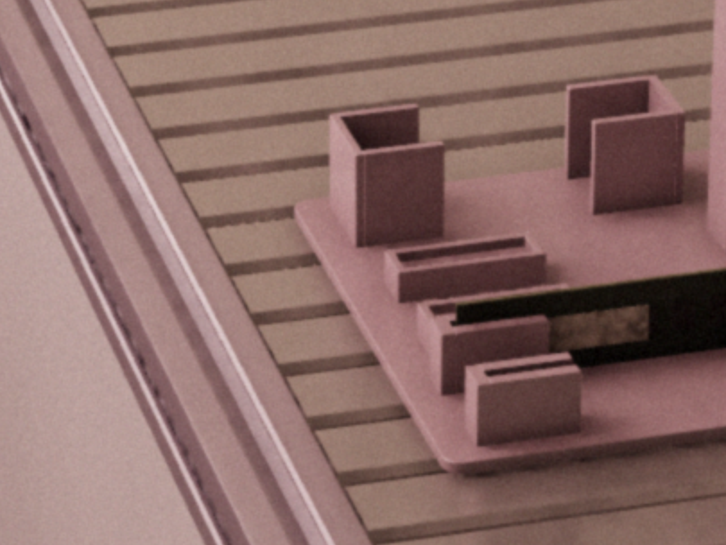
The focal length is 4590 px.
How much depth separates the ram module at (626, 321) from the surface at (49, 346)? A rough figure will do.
Approximately 0.4 m.
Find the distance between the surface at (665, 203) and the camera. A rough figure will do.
Approximately 1.7 m.
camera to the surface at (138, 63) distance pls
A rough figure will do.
Approximately 1.9 m.
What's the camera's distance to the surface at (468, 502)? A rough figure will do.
Approximately 1.5 m.
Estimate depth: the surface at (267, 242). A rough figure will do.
Approximately 1.7 m.
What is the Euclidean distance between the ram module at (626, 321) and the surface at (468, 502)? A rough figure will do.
Approximately 0.1 m.
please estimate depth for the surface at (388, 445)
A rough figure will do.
Approximately 1.6 m.
